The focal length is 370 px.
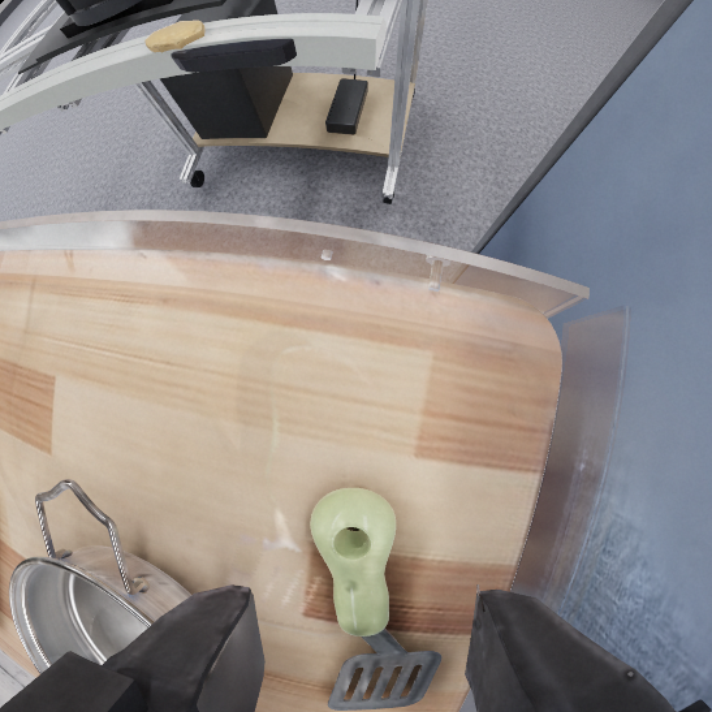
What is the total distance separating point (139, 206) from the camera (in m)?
0.75

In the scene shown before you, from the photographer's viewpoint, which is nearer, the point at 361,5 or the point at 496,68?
the point at 361,5

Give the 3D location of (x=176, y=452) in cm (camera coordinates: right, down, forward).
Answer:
(-5.6, 2.9, 10.2)

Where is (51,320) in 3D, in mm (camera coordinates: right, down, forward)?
(-118, -16, 108)

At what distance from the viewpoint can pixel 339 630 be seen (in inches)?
3.76

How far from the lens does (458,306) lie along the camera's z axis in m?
0.10

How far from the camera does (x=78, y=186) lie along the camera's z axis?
30.45 inches

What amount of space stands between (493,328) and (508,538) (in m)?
0.06

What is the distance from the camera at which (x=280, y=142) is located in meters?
0.65

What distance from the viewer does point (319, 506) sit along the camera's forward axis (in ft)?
0.28

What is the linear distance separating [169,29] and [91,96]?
130.7 cm

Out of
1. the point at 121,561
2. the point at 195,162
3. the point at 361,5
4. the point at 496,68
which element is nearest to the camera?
the point at 121,561

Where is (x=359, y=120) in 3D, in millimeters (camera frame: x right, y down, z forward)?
(2, -486, 649)

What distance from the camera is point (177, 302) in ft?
0.34

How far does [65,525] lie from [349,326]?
0.446ft

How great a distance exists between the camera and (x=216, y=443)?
10.2cm

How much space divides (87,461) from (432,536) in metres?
0.12

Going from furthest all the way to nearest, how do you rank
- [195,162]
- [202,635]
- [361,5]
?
[195,162] → [361,5] → [202,635]

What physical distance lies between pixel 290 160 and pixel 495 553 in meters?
0.84

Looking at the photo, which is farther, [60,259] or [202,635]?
[60,259]

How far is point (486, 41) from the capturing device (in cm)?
75.3

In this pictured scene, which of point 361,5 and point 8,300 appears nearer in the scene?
point 8,300

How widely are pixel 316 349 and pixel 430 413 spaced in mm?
36
